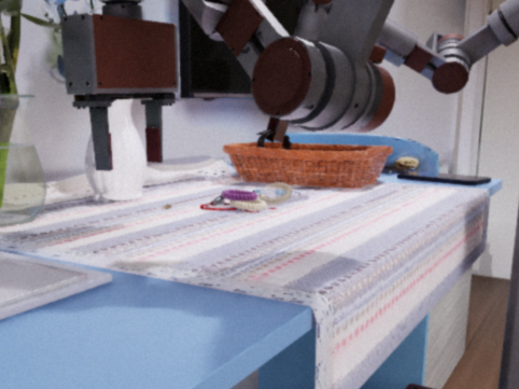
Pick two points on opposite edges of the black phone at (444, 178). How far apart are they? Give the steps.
True span ≈ 16.9 cm
Edge pixels: (397, 174), (489, 182)
Span in pixels = √((489 - 397)² + (182 - 174)²) = 92 px
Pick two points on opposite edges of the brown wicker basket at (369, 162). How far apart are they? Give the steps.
True span ≈ 28.5 cm
Edge pixels: (231, 162), (383, 167)
Span in pixels = √((383 - 231)² + (167 - 162)²) = 152 px
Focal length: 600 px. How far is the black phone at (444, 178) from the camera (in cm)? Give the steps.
Distance from the camera = focal length · true span / span in pixels = 600 · 16.9 / 92 = 110.2 cm
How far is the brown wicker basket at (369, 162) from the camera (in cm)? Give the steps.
Distance from the camera = focal length · true span / span in pixels = 600 · 28.5 / 152 = 112.5 cm
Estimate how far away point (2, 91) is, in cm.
74.4
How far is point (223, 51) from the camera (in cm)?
121.3
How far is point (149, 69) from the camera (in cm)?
71.8
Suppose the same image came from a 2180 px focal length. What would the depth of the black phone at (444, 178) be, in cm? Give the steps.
Distance from the camera = focal length · true span / span in pixels = 2180 · 16.9 / 92 = 400.5 cm
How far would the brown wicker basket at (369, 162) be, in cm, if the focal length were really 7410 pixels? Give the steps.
Distance from the camera = focal length · true span / span in pixels = 7410 · 28.5 / 152 = 1389.4 cm
